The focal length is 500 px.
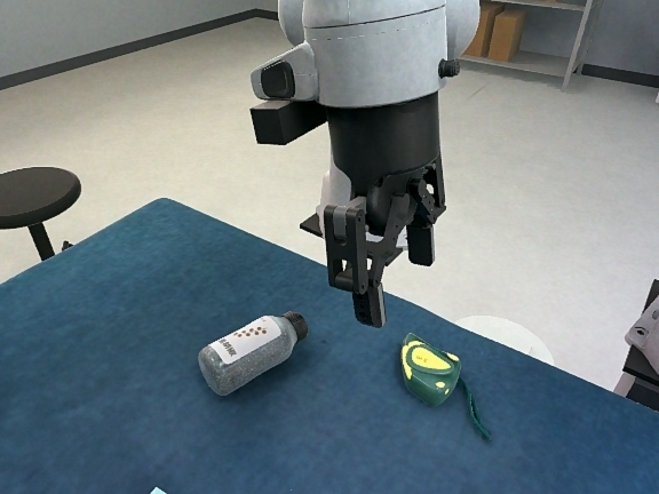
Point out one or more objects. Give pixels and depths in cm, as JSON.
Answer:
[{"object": "stool", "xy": [33, 201], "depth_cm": 142.3}, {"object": "grey bottle", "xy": [219, 358], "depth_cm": 54.5}]

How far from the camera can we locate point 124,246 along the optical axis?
2.619ft

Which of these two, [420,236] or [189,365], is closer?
[420,236]

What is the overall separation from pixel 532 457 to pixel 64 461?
47.6cm

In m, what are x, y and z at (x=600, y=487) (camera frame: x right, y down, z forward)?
(0.263, 0.234, 0.495)

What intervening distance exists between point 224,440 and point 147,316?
227mm

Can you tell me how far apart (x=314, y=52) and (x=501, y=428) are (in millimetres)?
441

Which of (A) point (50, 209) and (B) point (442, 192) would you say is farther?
(A) point (50, 209)

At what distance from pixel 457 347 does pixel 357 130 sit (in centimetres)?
40.5

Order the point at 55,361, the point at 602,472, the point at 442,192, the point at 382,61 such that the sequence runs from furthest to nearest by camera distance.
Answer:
1. the point at 55,361
2. the point at 602,472
3. the point at 442,192
4. the point at 382,61

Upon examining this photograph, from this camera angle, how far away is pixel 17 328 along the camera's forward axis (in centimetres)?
65.2

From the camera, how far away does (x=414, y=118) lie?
1.024 ft

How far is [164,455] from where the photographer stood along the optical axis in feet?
1.686

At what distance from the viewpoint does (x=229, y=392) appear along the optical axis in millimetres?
557

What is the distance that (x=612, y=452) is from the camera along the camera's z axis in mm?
526

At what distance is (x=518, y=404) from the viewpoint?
0.571 meters

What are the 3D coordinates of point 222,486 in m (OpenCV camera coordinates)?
(-0.104, 0.233, 0.489)

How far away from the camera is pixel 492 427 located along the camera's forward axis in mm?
547
